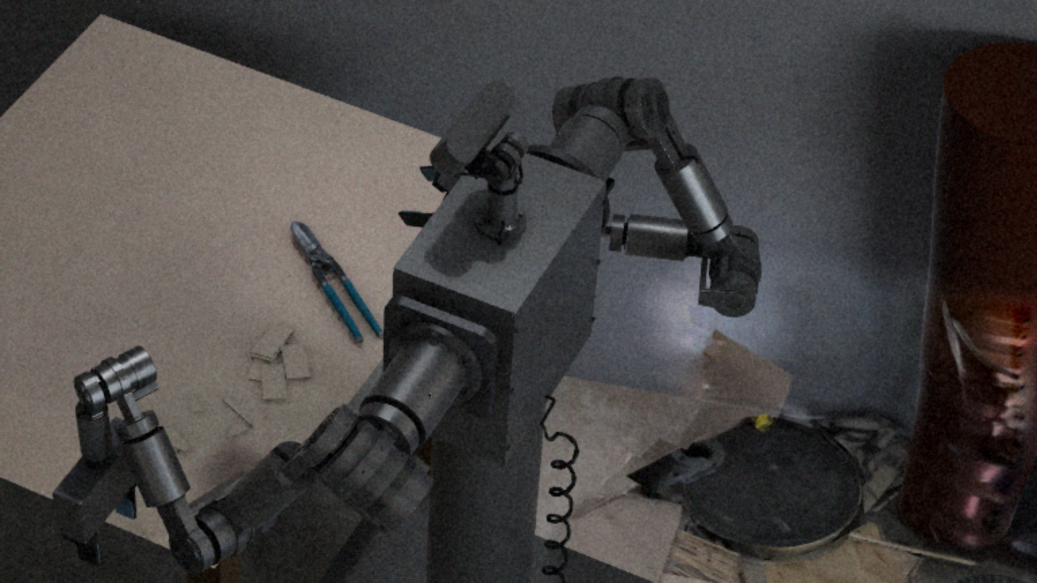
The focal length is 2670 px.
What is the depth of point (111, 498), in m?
3.539
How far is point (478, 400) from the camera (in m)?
3.434
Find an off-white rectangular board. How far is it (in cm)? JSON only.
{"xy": [273, 334], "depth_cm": 406.2}
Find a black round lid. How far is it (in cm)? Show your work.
Pixel: (752, 483)
Edges: (699, 436), (835, 538)
Span in the image = √((835 - 699)² + (538 - 436)²) = 170 px
Actual span ≈ 32.9 cm
Depth = focal length · actual span / span in the image = 2670 · 32.9 / 170 = 516.7 cm
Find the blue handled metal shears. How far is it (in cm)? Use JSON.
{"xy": [316, 258], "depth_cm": 416.9}
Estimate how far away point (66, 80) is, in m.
4.469
